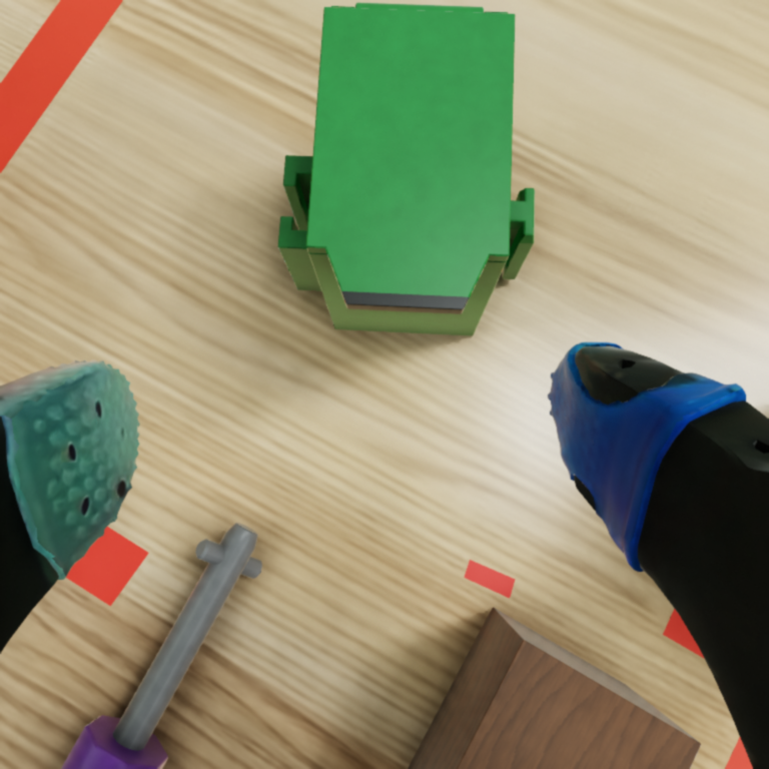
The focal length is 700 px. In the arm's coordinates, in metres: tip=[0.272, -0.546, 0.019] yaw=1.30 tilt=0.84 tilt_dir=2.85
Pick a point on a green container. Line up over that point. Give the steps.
Green container: at (375, 166)
Going straight down, the gripper lands at: (368, 426)
Gap right in the picture: about 0.007 m
Gap up in the picture: about 0.052 m
Picture right, in the arm's axes = (cos(yaw), sin(yaw)) = (cos(1.30), sin(1.30)) = (0.267, 0.964)
Picture up, in the arm's axes = (-sin(yaw), cos(yaw)) = (-0.964, 0.267)
Move = gap right * picture right + gap up * picture up = 0.007 * (0.267, 0.964) + 0.052 * (-0.964, 0.267) = (-0.048, 0.021) m
New position = tip + move = (0.272, -0.546) + (-0.048, 0.021) = (0.224, -0.525) m
Length of the move = sqrt((-0.048)^2 + 0.021^2) = 0.052 m
Lined up already (within 0.02 m)? 0.052 >= 0.02, so no
